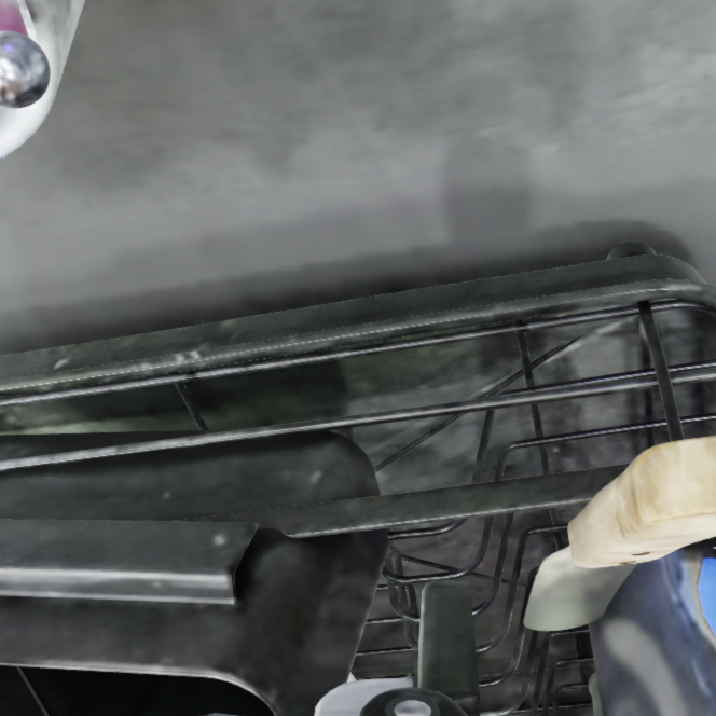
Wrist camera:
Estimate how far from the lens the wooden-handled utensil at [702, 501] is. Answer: about 19.2 cm
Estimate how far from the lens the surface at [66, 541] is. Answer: about 28.7 cm
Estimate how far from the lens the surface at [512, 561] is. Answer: about 48.8 cm
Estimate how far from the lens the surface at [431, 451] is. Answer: about 43.3 cm
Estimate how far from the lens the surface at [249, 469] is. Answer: about 30.9 cm
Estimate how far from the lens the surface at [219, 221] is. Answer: about 37.2 cm
